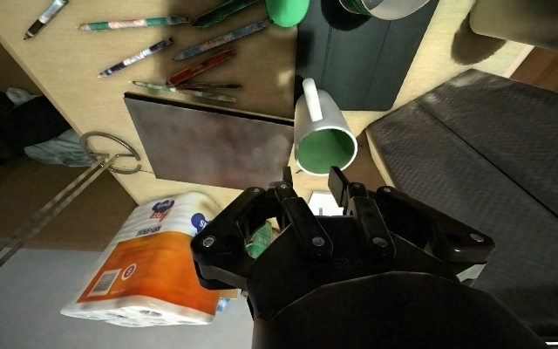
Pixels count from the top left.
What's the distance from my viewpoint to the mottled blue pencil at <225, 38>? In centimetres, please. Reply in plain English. Measured from the camera, the mottled blue pencil at <225, 38> is 29.4 cm away.
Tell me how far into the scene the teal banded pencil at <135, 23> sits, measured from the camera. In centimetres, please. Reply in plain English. The estimated depth of the teal banded pencil at <135, 23> from the camera is 28.3 cm.
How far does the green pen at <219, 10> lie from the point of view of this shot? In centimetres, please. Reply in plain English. The camera is separated from the green pen at <219, 10> by 26.8 cm.
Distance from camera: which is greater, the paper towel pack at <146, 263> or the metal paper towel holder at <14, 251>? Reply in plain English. Comparing the paper towel pack at <146, 263> with the metal paper towel holder at <14, 251>, the object at greater depth is the paper towel pack.
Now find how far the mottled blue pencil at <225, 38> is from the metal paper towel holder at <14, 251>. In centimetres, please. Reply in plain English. A straight line from the metal paper towel holder at <14, 251> to the mottled blue pencil at <225, 38> would be 47.8 cm long.
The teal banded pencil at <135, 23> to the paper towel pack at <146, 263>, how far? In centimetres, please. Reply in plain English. From the teal banded pencil at <135, 23> to the paper towel pack at <146, 263> it is 46.7 cm.
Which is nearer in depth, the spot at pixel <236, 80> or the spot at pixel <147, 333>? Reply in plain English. Between the spot at pixel <236, 80> and the spot at pixel <147, 333>, the one that comes first in depth is the spot at pixel <236, 80>.
